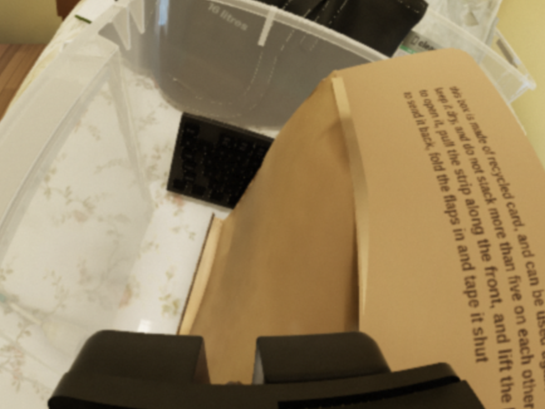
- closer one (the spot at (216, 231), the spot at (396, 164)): the spot at (396, 164)
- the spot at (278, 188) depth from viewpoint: 22.5cm
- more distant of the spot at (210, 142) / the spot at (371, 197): the spot at (210, 142)
